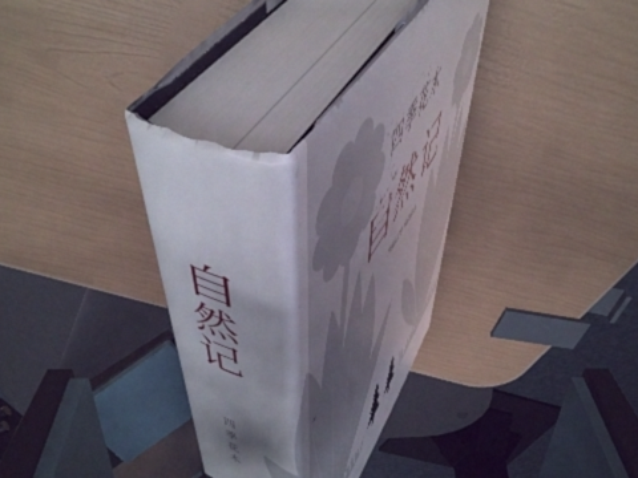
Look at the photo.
Tell me how far into the scene pixel (499, 19) sits, measured from the camera. I need it in mm. Tell me briefly. -> Around 260 mm.
As seen in the photo, which lies farther from the camera: pixel (469, 396) or pixel (242, 387)? Tell me briefly. -> It would be pixel (469, 396).
What's the depth of pixel (307, 106) in this frame in mm? Tell me briefly. -> The camera is 140 mm from pixel (307, 106).
Compute the depth of pixel (439, 189) in camera coordinates. I need it in mm. Tell me briefly. -> It's 260 mm away.
What's the range from the camera to pixel (184, 453) in mm? Tell me briefly. -> About 397 mm.
Distance between pixel (307, 106) and pixel (499, 19) please
I need it in mm. Tell me briefly. -> Roughly 150 mm.
